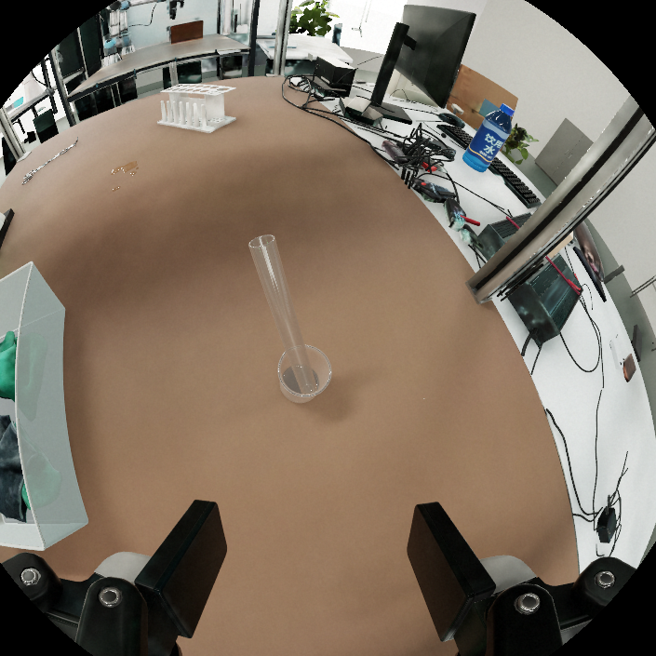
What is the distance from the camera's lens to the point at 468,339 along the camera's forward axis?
0.37 meters

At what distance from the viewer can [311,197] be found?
1.400 feet

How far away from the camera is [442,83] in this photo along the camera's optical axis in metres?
0.45

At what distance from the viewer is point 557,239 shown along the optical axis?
0.840 feet

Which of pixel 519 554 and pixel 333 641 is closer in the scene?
pixel 333 641

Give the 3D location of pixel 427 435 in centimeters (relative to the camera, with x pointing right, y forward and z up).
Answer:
(12.2, 29.6, -13.0)

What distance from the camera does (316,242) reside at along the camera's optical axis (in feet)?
1.26

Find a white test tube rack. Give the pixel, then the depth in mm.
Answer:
(202, 110), 441 mm

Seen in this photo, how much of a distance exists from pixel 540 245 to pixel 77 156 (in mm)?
1051

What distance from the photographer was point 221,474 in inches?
9.39

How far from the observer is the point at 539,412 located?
34.0 cm

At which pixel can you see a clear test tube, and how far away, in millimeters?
[292,334], 215 millimeters

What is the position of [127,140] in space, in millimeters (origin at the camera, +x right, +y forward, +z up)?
(-521, 453, 501)

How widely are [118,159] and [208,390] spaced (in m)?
0.61

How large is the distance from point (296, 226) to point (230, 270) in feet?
0.41

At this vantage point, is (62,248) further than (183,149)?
No

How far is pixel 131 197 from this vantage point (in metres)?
0.37

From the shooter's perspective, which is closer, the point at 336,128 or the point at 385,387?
the point at 385,387

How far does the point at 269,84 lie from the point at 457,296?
1005 mm
